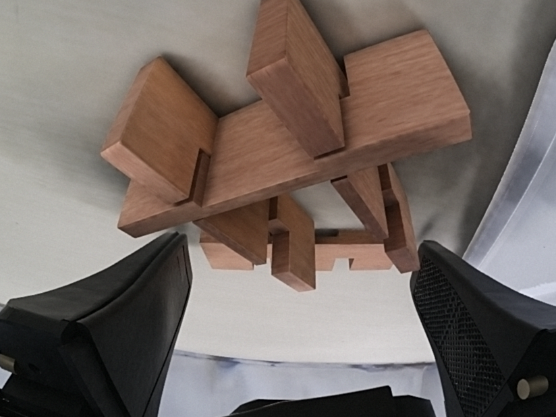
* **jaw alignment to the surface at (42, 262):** 0.149 meters left; 0.029 meters down
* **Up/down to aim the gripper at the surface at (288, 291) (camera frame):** down
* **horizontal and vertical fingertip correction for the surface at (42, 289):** 0.195 meters left; 0.077 meters down
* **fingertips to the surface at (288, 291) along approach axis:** 0.043 meters
